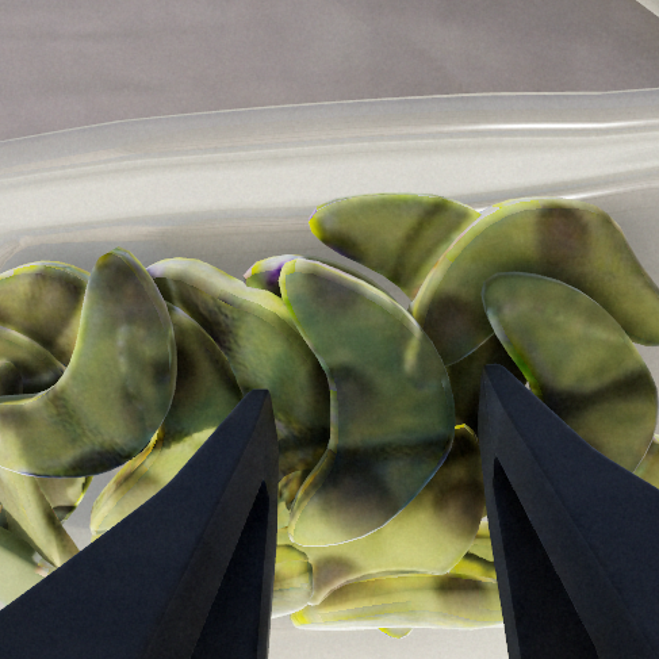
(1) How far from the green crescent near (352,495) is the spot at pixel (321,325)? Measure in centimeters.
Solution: Estimated: 3.0 cm.
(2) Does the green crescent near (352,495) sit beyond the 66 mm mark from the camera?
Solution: yes
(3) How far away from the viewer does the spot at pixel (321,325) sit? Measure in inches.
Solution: 4.3 in.
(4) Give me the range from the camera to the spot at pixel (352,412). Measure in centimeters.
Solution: Maybe 11.2 cm.
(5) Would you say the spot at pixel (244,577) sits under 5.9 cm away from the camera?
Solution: no
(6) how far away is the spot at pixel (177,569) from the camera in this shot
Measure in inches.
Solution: 2.6 in or so.
